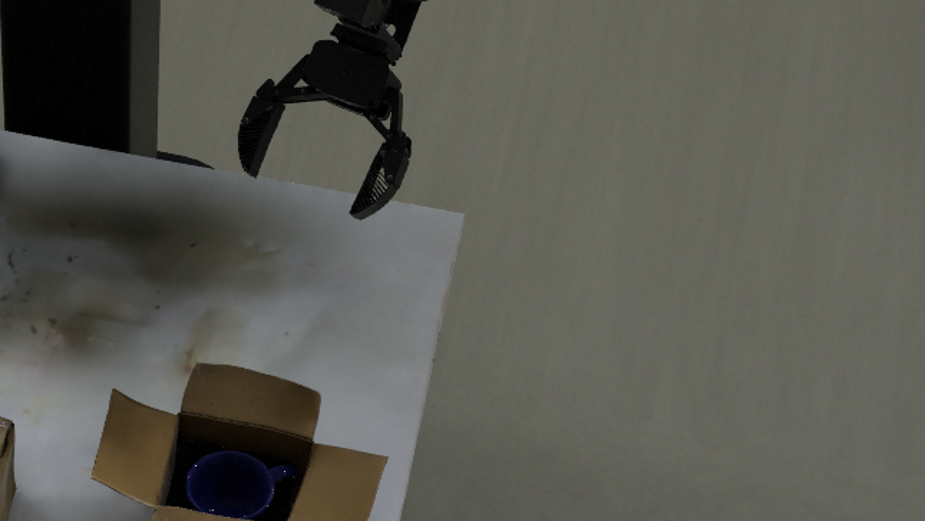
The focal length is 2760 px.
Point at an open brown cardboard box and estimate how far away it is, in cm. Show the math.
Location: (280, 424)
Edges: (98, 446), (371, 511)
Apparent size = √((371 − 98)² + (511 − 446)²) = 281 px
Real size ≈ 25.8 cm
Distance from the camera = focal length × real size ÷ apparent size = 2760 × 25.8 ÷ 281 = 253.4 cm
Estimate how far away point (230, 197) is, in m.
2.915
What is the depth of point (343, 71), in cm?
257.4
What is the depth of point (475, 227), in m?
3.897
